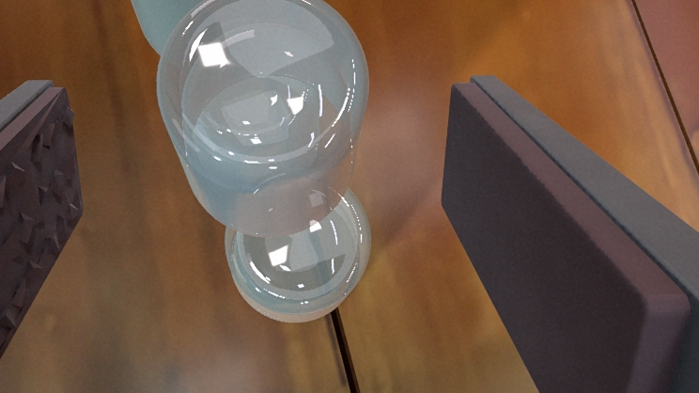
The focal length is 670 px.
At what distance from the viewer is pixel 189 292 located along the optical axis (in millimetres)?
248

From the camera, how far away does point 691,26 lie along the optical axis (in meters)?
0.286

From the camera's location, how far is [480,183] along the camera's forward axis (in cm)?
8.3

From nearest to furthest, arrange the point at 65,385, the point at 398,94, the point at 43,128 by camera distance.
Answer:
the point at 43,128 → the point at 65,385 → the point at 398,94

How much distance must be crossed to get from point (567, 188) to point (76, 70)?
0.239 meters

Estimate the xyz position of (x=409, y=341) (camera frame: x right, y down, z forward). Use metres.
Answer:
(0.022, 0.054, 0.253)

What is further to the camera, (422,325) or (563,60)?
(563,60)

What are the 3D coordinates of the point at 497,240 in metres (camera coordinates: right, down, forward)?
(0.017, 0.005, 0.077)

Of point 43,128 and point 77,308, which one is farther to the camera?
point 77,308

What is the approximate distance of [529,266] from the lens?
0.222 ft

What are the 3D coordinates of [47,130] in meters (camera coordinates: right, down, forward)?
(-0.037, -0.008, 0.080)

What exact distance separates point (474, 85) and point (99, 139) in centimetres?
19.8

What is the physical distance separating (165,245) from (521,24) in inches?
6.67

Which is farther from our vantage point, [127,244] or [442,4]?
[442,4]

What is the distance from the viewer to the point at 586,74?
0.911ft

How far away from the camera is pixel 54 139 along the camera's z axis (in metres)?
0.083

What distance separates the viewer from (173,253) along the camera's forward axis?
25.0cm

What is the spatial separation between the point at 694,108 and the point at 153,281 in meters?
0.226

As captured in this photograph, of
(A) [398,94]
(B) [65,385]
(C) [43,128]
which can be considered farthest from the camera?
(A) [398,94]

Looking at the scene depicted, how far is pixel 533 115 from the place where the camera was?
0.080 m

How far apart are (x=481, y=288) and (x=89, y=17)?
0.618 ft

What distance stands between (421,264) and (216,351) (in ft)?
0.273

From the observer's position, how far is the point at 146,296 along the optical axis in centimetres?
24.6
